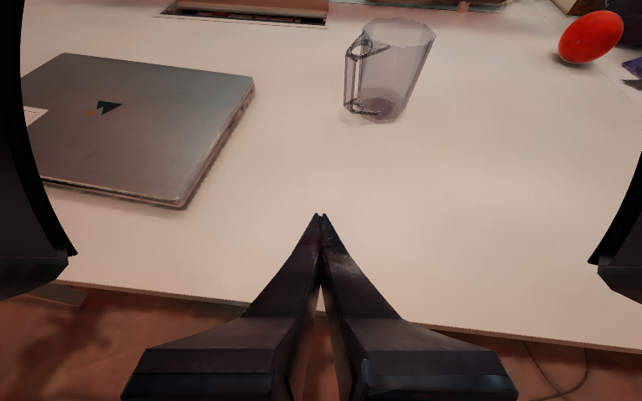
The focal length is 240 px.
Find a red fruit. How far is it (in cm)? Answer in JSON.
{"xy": [583, 37], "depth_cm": 40.3}
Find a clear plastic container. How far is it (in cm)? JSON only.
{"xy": [394, 55], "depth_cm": 25.3}
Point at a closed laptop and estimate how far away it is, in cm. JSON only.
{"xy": [104, 146], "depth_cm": 27.1}
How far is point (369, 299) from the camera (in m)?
0.07
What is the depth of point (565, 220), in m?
0.26
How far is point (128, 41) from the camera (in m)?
0.46
